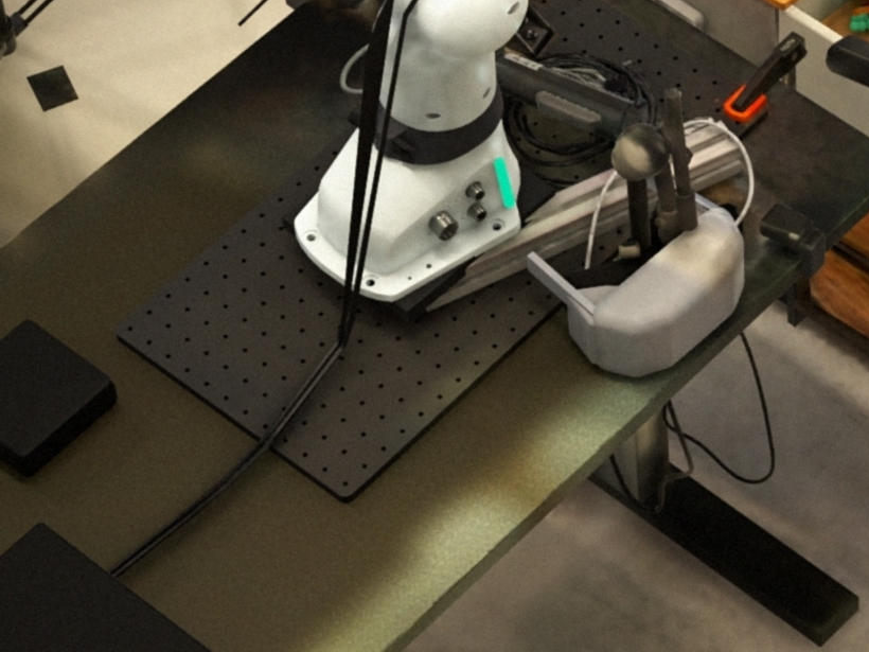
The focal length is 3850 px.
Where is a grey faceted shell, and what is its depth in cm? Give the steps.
Position in the image: (616, 307)
Edge pixels: (568, 321), (743, 255)
Span in the image = sqrt((743 - 568)**2 + (321 - 255)**2) = 187 px
Actual span ~ 17.4 cm
Distance = focal length * actual span / span in the image = 3850 * 17.4 / 187 = 358.2 cm
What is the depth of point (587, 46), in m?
3.836
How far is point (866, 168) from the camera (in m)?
3.740
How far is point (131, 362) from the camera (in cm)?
360.6
